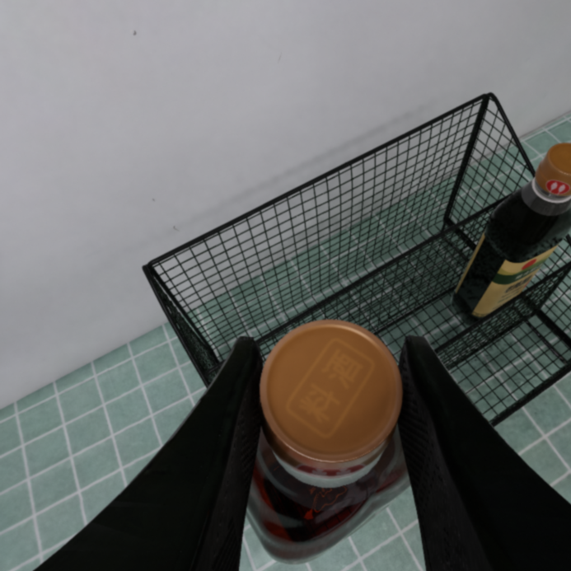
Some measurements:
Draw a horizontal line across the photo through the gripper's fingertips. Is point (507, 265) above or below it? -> above
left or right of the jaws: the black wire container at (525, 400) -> right
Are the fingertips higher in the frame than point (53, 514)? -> yes
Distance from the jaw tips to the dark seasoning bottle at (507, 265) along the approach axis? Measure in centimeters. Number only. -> 23.7
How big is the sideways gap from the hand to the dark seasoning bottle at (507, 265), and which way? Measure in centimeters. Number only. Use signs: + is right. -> 16.5
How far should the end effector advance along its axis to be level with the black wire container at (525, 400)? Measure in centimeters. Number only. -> 17.4
